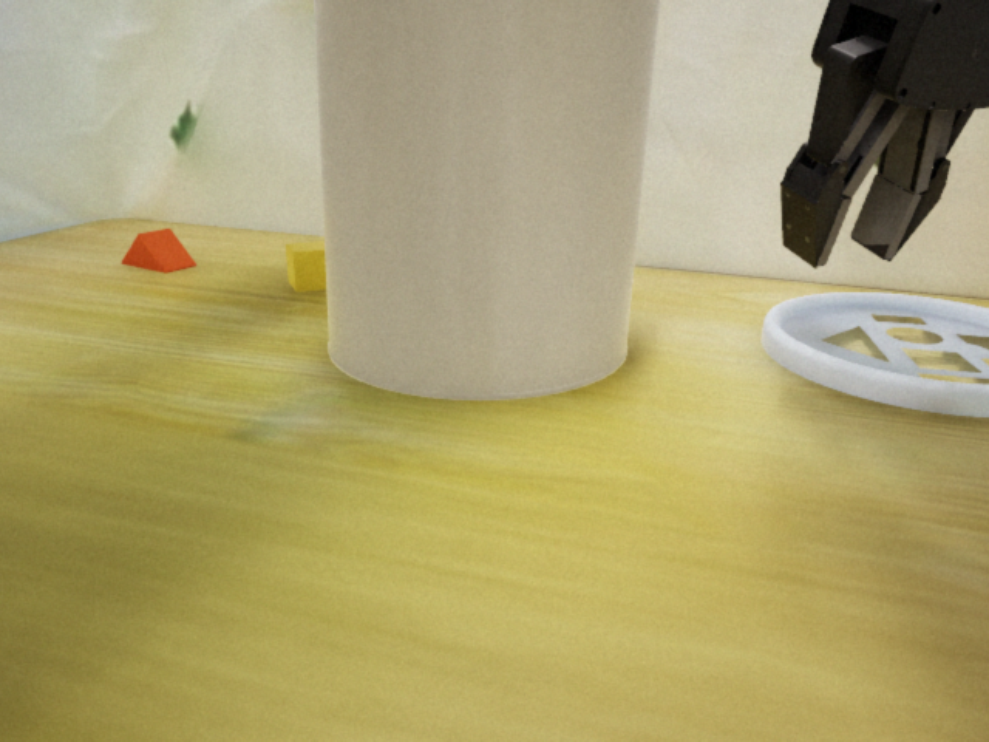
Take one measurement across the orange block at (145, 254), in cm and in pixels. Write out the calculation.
Real span ≈ 4.9 cm
Edges: (123, 259), (183, 247)
Span in the image = √((183 - 123)² + (259 - 247)²) = 61 px
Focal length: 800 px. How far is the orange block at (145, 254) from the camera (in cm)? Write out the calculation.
Distance = focal length · real span / span in the image = 800 · 4.9 / 61 = 64.3 cm
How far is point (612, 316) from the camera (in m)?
0.45
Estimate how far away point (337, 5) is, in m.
0.39
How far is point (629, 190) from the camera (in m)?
0.43
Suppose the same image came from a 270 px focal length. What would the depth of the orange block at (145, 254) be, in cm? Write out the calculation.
Distance = focal length · real span / span in the image = 270 · 4.9 / 61 = 21.7 cm
